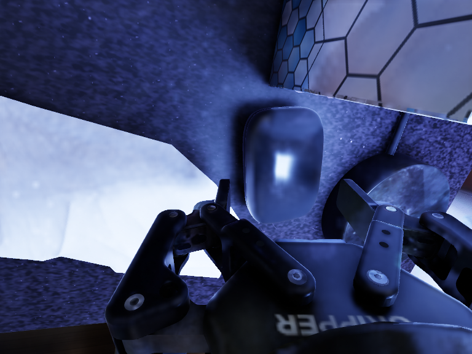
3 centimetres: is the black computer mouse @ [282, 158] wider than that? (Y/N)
Y

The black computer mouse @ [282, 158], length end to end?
around 8.6 centimetres

